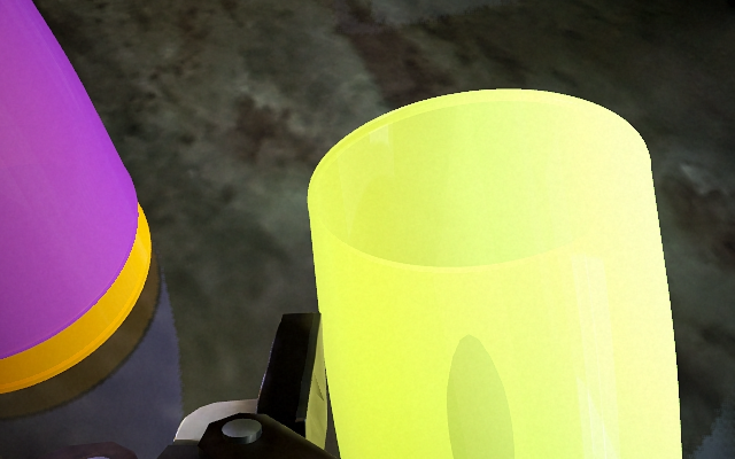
### i need the depth for pixel (232, 393)
20.3 centimetres.

### In this picture, how far from the camera is pixel (208, 305)?
21.8 centimetres.

### Does pixel (543, 10) lie beyond 70 centimetres of the camera? Yes or no?
No.

### Compute the depth of pixel (208, 250) in camera coordinates.
22.8 centimetres.

